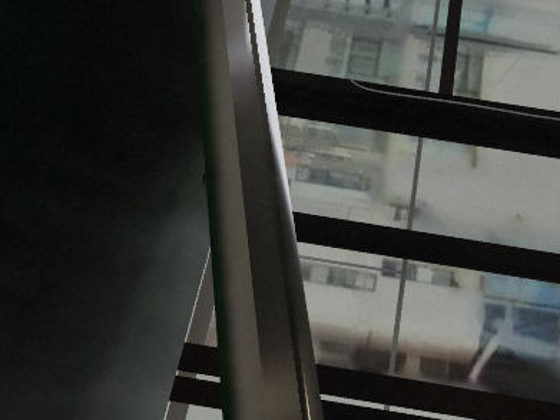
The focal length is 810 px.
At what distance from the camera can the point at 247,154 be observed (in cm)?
13.6

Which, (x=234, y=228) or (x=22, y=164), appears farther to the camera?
(x=22, y=164)

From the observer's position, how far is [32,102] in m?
0.23

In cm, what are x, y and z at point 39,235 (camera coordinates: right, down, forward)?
(-7.1, 0.8, 24.6)

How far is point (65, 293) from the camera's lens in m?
0.27

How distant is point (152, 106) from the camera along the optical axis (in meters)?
0.34

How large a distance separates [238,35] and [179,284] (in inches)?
11.50

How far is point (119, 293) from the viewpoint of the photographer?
33.3 cm

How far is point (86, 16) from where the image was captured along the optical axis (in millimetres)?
256

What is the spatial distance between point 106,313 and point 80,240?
0.05 meters

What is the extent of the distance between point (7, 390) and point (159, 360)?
0.18 meters

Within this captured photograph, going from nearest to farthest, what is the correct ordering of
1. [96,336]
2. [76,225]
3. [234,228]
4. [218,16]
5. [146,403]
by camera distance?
[234,228]
[218,16]
[76,225]
[96,336]
[146,403]

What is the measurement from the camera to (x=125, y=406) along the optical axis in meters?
0.37

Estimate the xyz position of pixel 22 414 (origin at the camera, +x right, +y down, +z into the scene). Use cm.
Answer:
(-7.8, 6.2, 25.4)

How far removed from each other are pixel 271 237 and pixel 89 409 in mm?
215

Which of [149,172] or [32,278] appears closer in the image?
[32,278]

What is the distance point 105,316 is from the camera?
12.57 inches

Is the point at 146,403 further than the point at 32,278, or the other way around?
the point at 146,403

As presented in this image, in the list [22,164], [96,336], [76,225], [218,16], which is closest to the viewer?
[218,16]

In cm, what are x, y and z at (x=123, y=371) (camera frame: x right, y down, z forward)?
(-6.7, 7.0, 35.6)

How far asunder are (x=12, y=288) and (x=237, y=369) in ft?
0.50

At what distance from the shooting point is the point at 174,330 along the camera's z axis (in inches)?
17.29

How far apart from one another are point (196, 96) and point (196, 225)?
0.261ft
